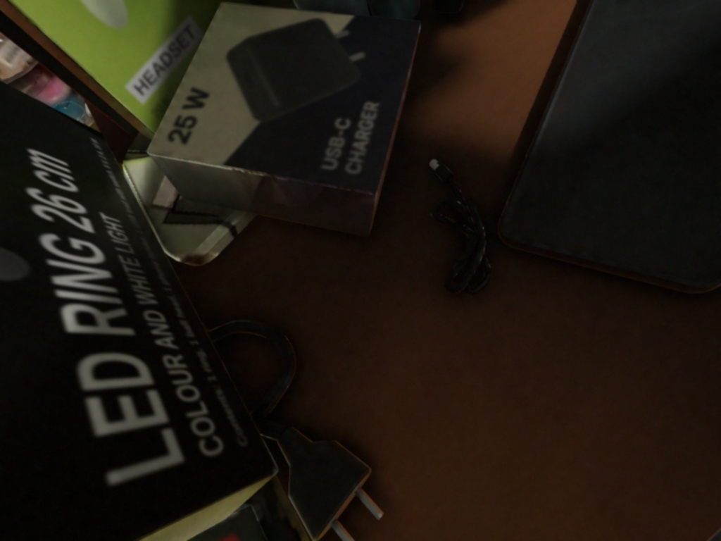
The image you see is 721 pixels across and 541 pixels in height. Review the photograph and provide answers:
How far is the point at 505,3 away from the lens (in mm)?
199

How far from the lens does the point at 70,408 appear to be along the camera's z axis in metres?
0.089

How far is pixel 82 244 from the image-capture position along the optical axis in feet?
0.454

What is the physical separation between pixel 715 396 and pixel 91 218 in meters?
0.254

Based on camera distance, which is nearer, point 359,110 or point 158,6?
point 359,110

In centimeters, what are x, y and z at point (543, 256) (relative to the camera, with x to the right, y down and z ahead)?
(7.8, -0.6, 14.3)

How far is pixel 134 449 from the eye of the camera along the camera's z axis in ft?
0.303

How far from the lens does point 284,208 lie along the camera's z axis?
166 millimetres

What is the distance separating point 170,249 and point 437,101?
171 mm

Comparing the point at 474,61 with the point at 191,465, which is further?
the point at 474,61

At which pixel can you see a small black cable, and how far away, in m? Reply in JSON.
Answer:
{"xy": [468, 229], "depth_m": 0.146}

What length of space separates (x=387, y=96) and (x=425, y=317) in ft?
0.323

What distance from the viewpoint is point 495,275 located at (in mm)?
147

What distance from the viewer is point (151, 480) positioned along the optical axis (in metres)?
0.089

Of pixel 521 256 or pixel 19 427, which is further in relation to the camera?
pixel 521 256

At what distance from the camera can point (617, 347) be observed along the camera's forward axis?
125mm

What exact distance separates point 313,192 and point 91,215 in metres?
0.106

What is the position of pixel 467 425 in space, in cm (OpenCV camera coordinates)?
(4.1, 6.0, 13.0)
